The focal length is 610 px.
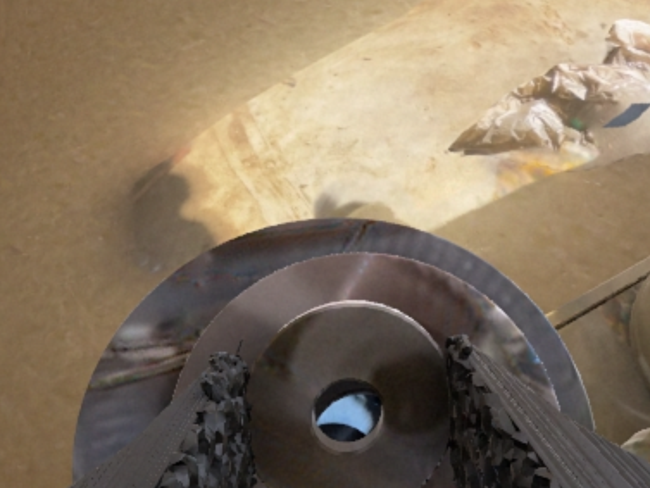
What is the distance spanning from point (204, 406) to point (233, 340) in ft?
0.148

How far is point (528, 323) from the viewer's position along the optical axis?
13.0cm

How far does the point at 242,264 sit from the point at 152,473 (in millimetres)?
86

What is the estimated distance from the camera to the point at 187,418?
0.241 feet

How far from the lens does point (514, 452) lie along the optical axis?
61 mm

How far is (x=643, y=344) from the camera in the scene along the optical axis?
0.255 metres

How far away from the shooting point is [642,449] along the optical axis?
0.195m

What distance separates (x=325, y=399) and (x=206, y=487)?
0.054 metres

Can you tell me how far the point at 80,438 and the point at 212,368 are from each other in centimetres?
6.0

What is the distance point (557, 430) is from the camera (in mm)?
62

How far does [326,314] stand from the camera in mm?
99

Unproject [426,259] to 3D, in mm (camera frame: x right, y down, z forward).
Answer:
(24, 4, 140)

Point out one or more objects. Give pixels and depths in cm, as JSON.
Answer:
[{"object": "large grey washer", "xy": [328, 330], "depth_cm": 9.9}]

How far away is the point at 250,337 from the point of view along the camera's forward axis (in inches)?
4.84

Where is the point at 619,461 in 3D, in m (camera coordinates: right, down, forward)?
(0.030, 0.021, 0.053)
